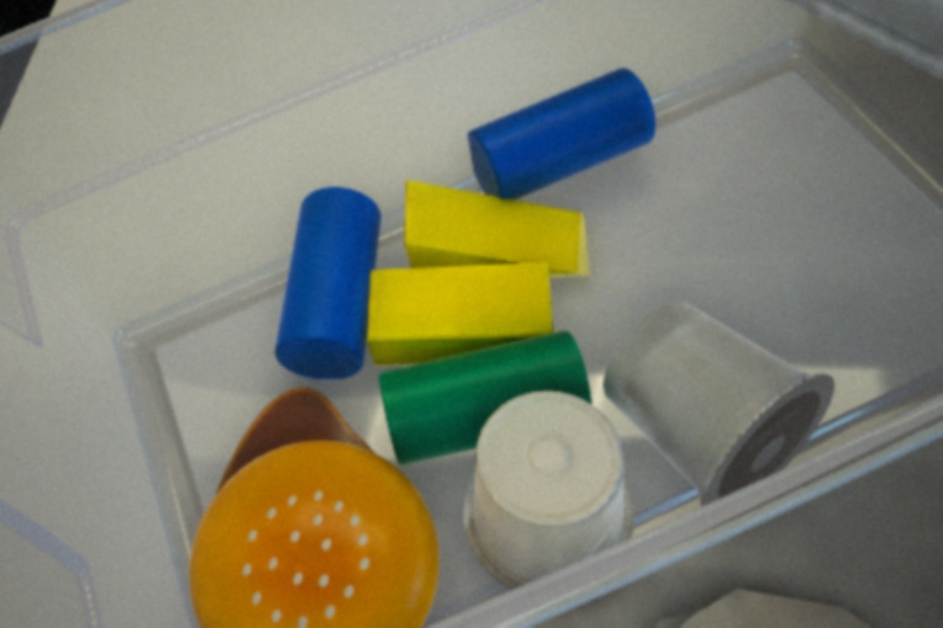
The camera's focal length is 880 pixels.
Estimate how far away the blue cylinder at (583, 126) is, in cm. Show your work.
Physical size ≈ 6.6 cm
Opposite edges: (475, 172), (650, 99)
Size in the image = √((650 − 475)² + (172 − 99)²) = 190 px
Distance = focal length × physical size / size in the image = 880 × 6.6 / 190 = 30.6 cm
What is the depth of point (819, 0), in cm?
17.6
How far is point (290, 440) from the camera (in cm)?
27.9
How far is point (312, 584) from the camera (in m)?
0.23
